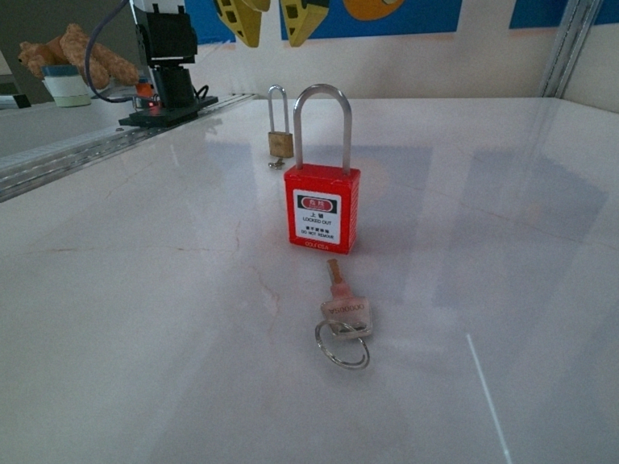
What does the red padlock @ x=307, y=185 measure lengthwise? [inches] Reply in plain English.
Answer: Estimated 3.4in.
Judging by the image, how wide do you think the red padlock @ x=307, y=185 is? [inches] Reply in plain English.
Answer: Somewhere near 1.5in.
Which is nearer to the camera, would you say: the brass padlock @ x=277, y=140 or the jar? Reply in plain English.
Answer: Pretty sure it's the brass padlock.
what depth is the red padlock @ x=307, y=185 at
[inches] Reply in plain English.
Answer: It's roughly 6.1in from the lens.
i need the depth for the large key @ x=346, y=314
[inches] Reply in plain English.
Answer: About 5.0in.
